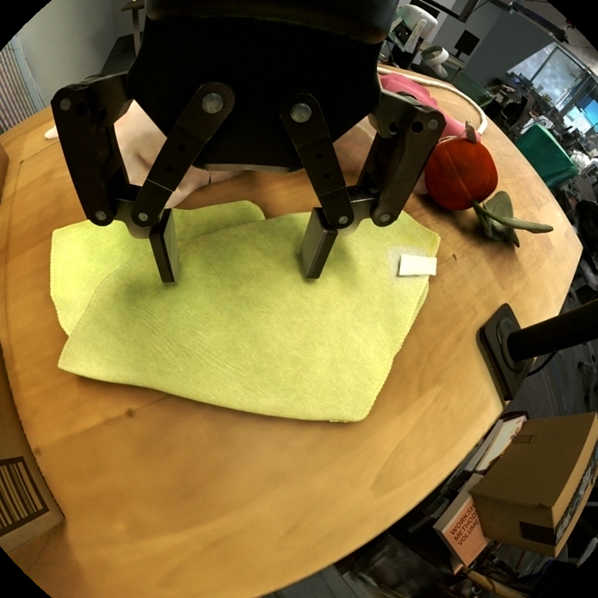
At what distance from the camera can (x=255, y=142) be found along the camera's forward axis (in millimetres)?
78

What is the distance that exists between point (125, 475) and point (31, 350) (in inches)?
4.26

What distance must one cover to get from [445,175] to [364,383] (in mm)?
192

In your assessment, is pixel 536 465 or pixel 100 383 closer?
pixel 100 383

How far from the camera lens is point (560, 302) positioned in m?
0.265

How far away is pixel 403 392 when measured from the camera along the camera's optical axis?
0.546 feet

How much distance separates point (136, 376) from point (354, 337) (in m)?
0.121

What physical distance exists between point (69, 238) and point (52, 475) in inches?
6.36

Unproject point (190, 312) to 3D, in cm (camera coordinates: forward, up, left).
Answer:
(12.9, -0.7, 5.6)

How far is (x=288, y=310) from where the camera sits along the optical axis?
0.462 feet

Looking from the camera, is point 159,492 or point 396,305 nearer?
point 159,492

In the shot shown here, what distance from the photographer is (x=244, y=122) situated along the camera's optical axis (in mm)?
72

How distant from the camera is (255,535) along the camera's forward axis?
0.375 ft

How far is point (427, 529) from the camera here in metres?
0.555

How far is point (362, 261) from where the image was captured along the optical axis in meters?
0.166

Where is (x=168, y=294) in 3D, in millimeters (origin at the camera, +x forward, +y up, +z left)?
(131, 3, 70)

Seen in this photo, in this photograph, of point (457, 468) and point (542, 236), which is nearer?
point (542, 236)
